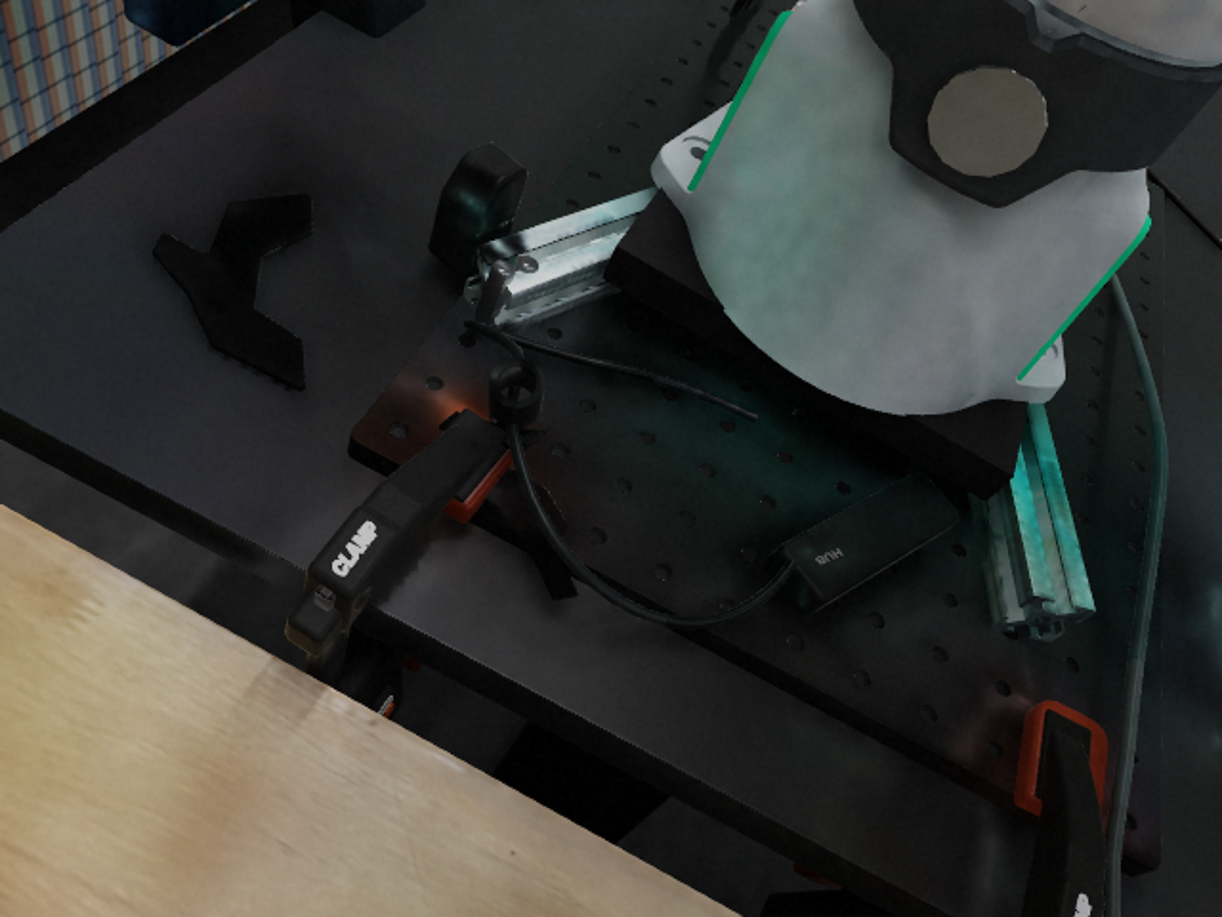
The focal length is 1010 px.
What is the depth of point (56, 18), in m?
1.101
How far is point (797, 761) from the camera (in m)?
0.325
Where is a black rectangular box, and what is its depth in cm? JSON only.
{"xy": [898, 516], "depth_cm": 37.0}
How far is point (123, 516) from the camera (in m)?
1.088
